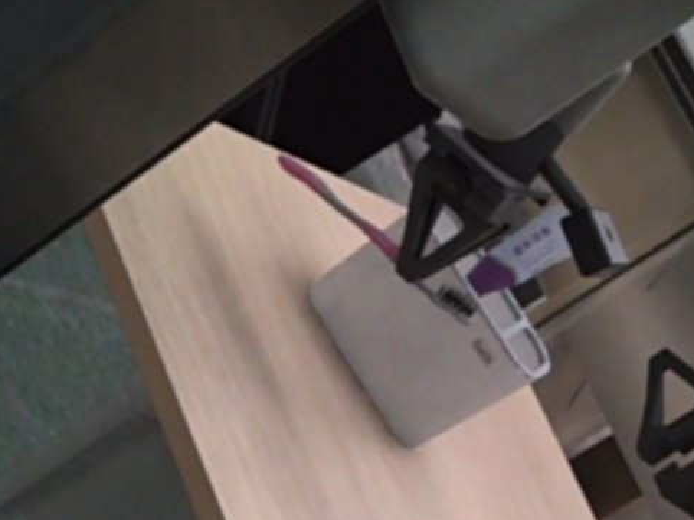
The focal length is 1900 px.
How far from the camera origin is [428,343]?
4.464ft

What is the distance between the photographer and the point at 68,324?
2322 mm

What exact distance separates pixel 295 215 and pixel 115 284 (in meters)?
0.30

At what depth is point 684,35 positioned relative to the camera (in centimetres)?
300.8

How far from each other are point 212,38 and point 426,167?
36.5 centimetres

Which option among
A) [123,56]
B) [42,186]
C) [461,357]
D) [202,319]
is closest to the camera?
[123,56]

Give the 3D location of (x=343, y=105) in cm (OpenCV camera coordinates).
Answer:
(-0.5, -21.9, 270.3)

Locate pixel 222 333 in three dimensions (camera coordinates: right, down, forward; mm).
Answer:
(-82, 48, 1252)

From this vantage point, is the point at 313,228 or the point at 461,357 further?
the point at 313,228

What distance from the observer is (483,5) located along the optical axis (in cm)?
91.3

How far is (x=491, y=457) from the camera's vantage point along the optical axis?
5.001 ft

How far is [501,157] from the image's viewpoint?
1.22 metres

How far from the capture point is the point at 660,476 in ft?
3.78

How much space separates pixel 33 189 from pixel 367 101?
176.1 cm

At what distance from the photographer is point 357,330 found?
138.1 centimetres

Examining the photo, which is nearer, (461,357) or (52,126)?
(52,126)

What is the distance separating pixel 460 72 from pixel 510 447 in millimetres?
700

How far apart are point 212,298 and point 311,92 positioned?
58.65 inches

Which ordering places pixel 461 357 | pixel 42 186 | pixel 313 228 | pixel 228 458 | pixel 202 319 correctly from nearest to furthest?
pixel 42 186, pixel 228 458, pixel 202 319, pixel 461 357, pixel 313 228

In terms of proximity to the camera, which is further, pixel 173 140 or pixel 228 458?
pixel 228 458

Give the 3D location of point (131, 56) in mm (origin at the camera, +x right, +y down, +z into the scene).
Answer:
(-100, -94, 886)

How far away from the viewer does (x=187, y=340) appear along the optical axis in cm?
120.6

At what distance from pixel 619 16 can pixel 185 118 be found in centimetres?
21.7
